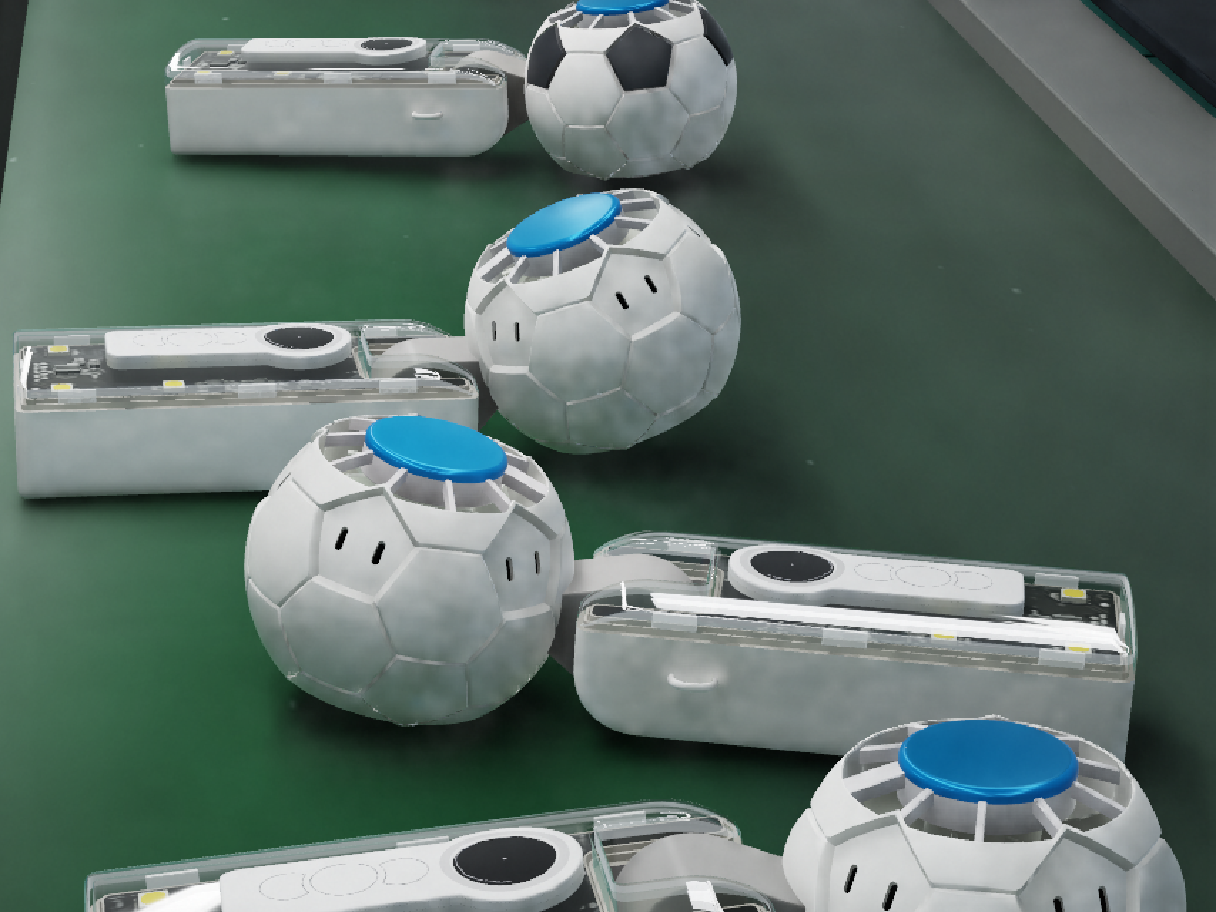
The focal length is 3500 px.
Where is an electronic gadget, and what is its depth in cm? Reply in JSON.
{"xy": [449, 100], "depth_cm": 106.3}
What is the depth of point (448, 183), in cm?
106.9
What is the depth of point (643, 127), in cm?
104.4
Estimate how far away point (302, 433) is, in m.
0.805
